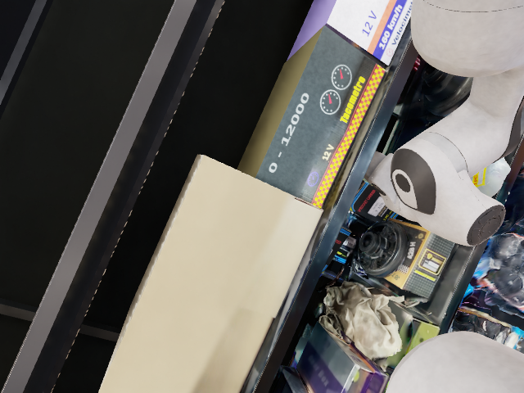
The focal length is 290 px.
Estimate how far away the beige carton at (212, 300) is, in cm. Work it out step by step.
Physical size ~ 23.2 cm
Endpoints: (145, 271), (270, 326)
Size in pixels = sqrt((270 - 145)**2 + (326 - 271)**2) = 137 px
Distance from the camera = focal length * physical size / size in pixels = 290 * 23.2 / 137 = 49.1 cm
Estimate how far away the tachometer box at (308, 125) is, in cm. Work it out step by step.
Physical size ~ 25.8 cm
Endpoints: (279, 189), (347, 41)
Size in pixels = sqrt((347 - 279)**2 + (189 - 41)**2) = 163 px
Distance from the camera = focal length * physical size / size in pixels = 290 * 25.8 / 163 = 45.9 cm
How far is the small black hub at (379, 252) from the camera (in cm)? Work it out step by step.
Physical size ~ 12.4 cm
Endpoints: (369, 274), (395, 222)
Size in pixels = sqrt((395 - 369)**2 + (274 - 222)**2) = 58 px
Distance from the camera = focal length * physical size / size in pixels = 290 * 12.4 / 58 = 62.0 cm
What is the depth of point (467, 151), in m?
0.402
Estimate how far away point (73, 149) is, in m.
0.738
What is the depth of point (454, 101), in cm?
61.0
